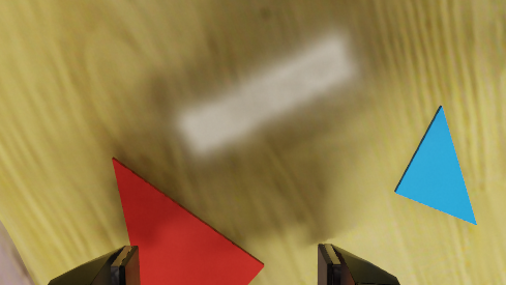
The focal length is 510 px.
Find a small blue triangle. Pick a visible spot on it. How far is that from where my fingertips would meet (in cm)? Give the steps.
Where the fingertips would meet: at (229, 268), depth ≈ 20.3 cm
Small blue triangle: at (434, 160), depth ≈ 22.2 cm
Ahead = object depth - fingertip depth = 22.2 - 20.3 = 1.9 cm
Right of the fingertips ≈ 8.9 cm
Down from the fingertips ≈ -4.4 cm
Total distance = √(ahead² + right² + down²) = √(1.9² + 8.9² + (-4.4)²) = 10.1 cm
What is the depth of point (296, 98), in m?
0.215
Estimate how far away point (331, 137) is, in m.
0.220
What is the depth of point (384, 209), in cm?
23.2
